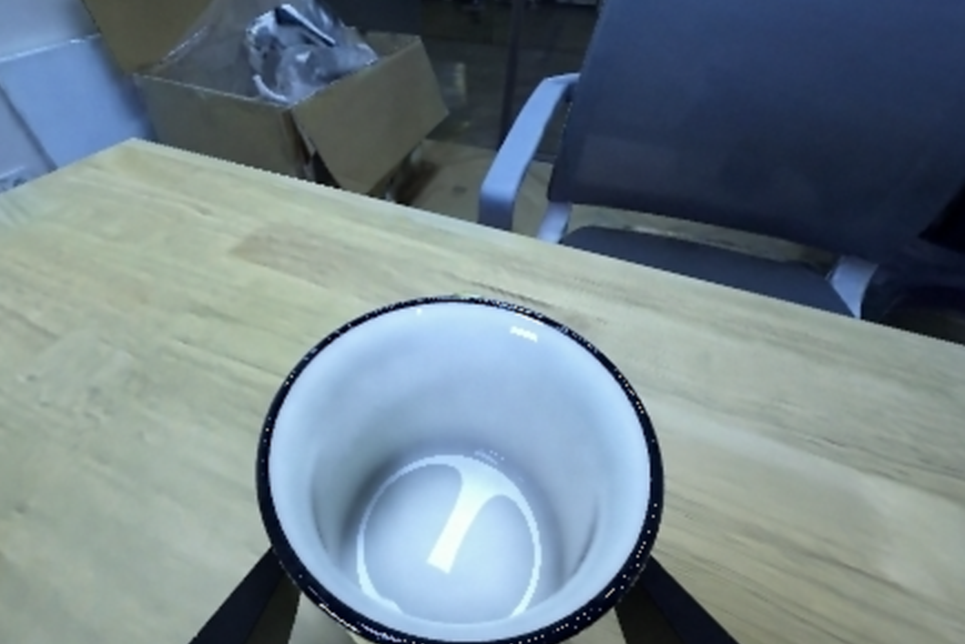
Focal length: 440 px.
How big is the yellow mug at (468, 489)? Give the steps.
Real size ≈ 9.3 cm
Edge pixels: (321, 342), (598, 619)
Apparent size = √((598 - 321)² + (619 - 342)²) = 392 px
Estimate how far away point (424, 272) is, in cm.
31.7
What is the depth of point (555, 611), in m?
0.083
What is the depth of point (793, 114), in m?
0.587
